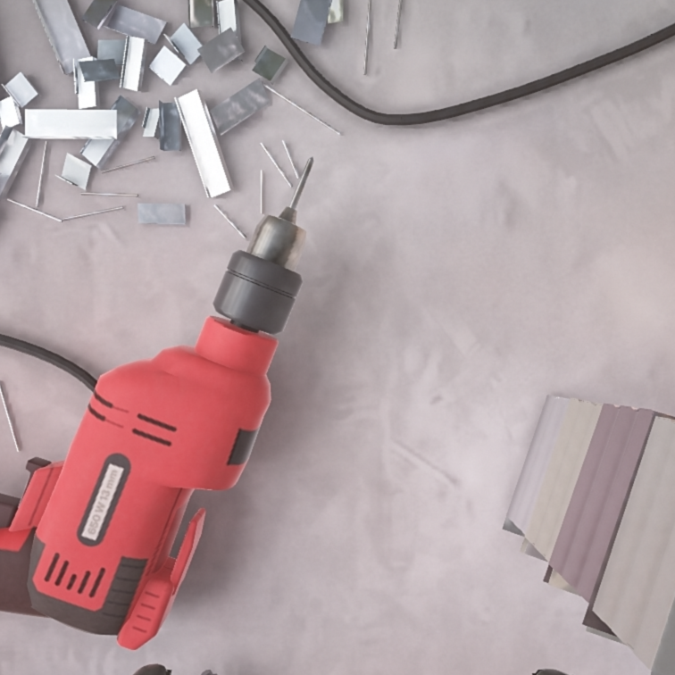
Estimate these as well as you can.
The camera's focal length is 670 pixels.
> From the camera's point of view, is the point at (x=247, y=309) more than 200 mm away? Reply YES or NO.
YES.
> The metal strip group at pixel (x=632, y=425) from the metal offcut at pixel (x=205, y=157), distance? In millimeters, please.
Approximately 270 mm.
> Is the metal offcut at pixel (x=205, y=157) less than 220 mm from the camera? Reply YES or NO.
NO.
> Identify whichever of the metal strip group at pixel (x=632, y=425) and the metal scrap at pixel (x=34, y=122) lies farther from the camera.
The metal scrap.
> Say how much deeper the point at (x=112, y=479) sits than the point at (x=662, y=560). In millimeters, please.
Approximately 112 mm.
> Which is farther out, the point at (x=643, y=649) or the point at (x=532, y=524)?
The point at (x=532, y=524).
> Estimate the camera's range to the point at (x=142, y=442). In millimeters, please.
Approximately 318 mm.
